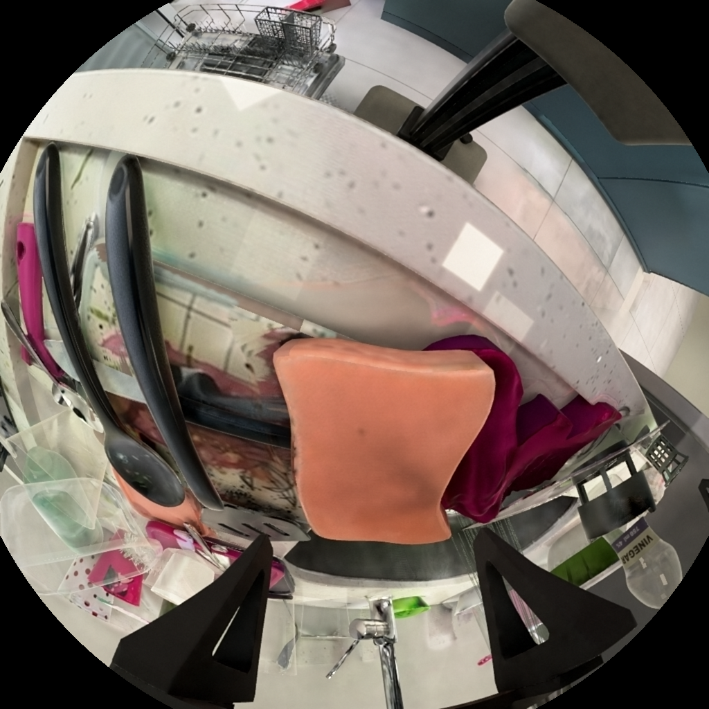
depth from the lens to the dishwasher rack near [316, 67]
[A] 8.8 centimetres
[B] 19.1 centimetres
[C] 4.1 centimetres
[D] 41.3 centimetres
[D] 41.3 centimetres

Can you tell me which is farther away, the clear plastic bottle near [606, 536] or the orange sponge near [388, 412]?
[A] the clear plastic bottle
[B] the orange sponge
[A] the clear plastic bottle

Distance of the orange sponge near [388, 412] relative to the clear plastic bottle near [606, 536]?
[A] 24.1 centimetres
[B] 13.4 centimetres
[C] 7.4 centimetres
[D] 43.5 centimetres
[D] 43.5 centimetres

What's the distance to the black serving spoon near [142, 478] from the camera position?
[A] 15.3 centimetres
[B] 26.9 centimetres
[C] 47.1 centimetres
[A] 15.3 centimetres

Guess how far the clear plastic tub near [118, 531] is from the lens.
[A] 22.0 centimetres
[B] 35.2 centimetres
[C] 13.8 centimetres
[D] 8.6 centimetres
[C] 13.8 centimetres

